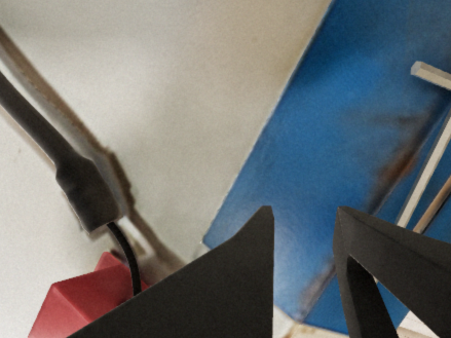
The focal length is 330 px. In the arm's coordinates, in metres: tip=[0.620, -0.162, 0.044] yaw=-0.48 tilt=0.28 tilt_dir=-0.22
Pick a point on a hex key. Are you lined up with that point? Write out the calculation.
Hex key: pixel (407, 210)
Going straight down, the gripper lands at: (236, 141)
Error right in the image ≈ 0.064 m
Error up in the image ≈ -0.020 m
Image right, in the arm's axes = (cos(yaw), sin(yaw)) = (cos(-0.48), sin(-0.48)) = (0.887, -0.462)
Image up, in the arm's axes = (-sin(yaw), cos(yaw)) = (0.462, 0.887)
Move = error right · image right + error up · image up = 0.064 · (0.887, -0.462) + (-0.020) · (0.462, 0.887) = (0.048, -0.047) m
Target = tip + move = (0.620, -0.162) + (0.048, -0.047) = (0.668, -0.209) m
Distance to move = √(0.048² + (-0.047)²) = 0.067 m
Lined up (within 0.02 m)? 0.067 ≥ 0.02, so no
